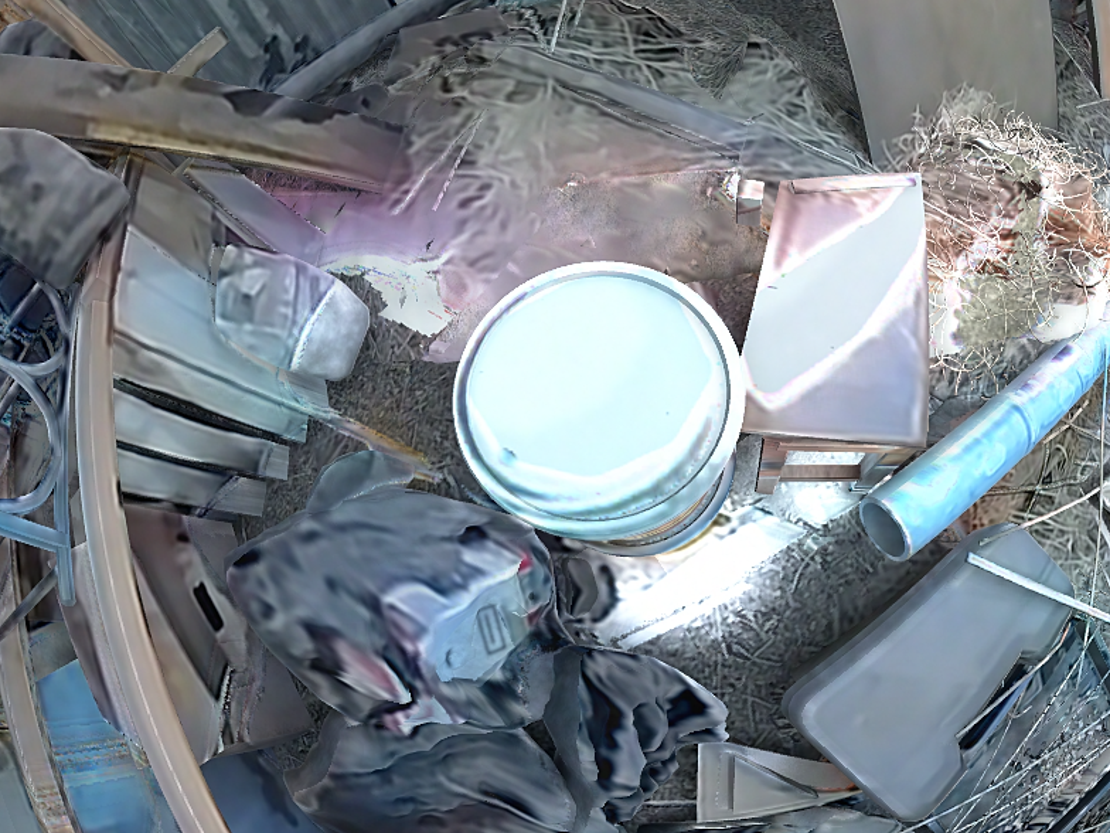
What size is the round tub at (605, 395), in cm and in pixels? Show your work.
Physical size: about 19.2 cm
Opposite edges: (451, 401), (744, 401)
Size in pixels = 744 - 451 = 293 px
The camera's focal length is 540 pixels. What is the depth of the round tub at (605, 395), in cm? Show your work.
Depth = focal length * physical size / size in pixels = 540 * 19.2 / 293 = 35.4 cm
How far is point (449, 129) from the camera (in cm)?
74.0
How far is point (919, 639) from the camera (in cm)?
41.7
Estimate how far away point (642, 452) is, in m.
0.34
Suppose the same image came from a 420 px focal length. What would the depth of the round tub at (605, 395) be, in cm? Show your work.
Depth = focal length * physical size / size in pixels = 420 * 19.2 / 293 = 27.5 cm
